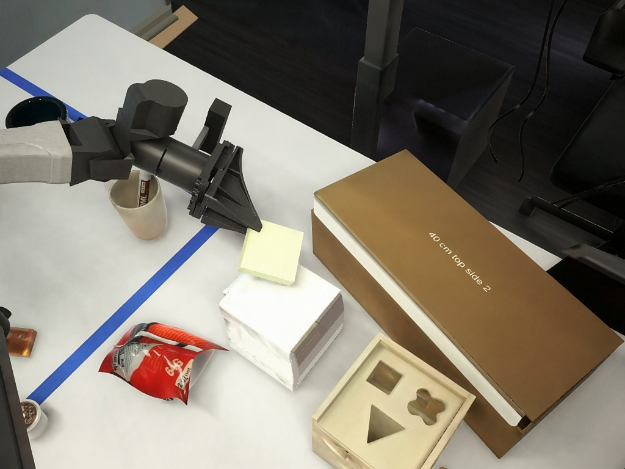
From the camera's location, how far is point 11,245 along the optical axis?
1.002 metres

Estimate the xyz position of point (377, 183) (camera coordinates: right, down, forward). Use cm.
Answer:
(9.8, -7.7, 90.4)

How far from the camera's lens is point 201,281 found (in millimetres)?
967

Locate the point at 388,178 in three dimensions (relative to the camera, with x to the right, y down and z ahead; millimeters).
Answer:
(116, -86, 915)

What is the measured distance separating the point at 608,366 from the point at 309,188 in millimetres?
557

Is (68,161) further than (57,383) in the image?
No

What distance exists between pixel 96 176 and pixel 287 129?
19.06 inches

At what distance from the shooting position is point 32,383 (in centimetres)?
86.8

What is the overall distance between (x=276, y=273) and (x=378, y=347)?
0.160 metres

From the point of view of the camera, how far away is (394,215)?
0.867 meters

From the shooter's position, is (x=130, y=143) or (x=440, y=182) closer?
(x=130, y=143)

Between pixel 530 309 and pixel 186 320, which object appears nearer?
pixel 530 309

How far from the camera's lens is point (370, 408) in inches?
28.31

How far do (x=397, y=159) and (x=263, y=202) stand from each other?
0.837 ft

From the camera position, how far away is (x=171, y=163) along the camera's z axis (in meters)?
0.787

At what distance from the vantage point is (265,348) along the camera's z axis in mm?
806

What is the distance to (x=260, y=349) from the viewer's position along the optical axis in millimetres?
823

